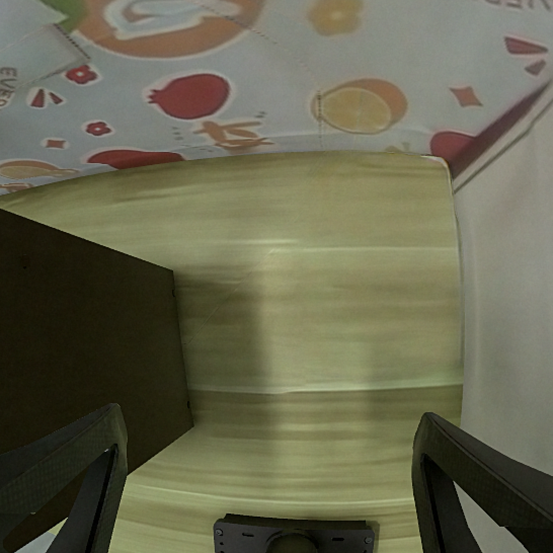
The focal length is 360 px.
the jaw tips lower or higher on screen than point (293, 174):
lower
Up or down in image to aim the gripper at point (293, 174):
up
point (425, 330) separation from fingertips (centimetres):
35
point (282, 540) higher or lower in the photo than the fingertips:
lower
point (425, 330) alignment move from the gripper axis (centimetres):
right 18, then down 12
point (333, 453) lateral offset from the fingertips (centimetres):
right 7
